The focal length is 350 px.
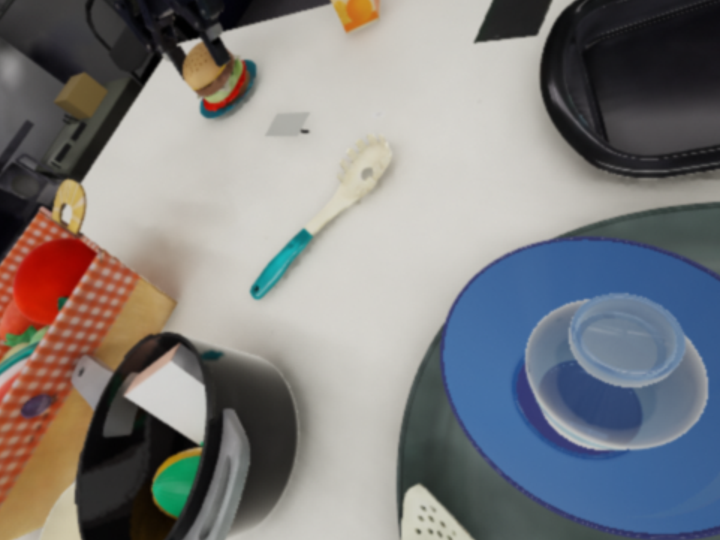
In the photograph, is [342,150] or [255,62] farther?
[255,62]

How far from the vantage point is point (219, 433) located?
0.531ft

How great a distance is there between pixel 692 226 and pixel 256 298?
0.877ft

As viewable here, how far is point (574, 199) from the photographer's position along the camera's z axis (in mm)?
224

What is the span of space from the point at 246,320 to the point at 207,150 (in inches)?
10.07

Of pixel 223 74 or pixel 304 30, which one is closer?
pixel 223 74

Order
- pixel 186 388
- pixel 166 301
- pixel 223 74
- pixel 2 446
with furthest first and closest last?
pixel 223 74 → pixel 166 301 → pixel 2 446 → pixel 186 388

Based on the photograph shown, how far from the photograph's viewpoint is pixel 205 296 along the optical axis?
1.052 ft

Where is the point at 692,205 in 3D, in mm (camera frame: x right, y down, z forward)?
(143, -29, 167)

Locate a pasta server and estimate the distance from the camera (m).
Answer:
(352, 190), 0.292 m

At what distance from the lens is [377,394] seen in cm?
22.5

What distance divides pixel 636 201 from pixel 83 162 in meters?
2.240

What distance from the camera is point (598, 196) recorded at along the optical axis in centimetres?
21.9

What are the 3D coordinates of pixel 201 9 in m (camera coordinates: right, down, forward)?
(-0.167, -0.272, 0.335)

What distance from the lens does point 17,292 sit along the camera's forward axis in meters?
0.267

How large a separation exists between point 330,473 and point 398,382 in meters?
0.070

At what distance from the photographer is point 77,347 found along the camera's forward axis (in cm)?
25.4

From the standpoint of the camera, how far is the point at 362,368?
0.771ft

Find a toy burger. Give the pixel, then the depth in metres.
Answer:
[201, 74], 0.382 metres
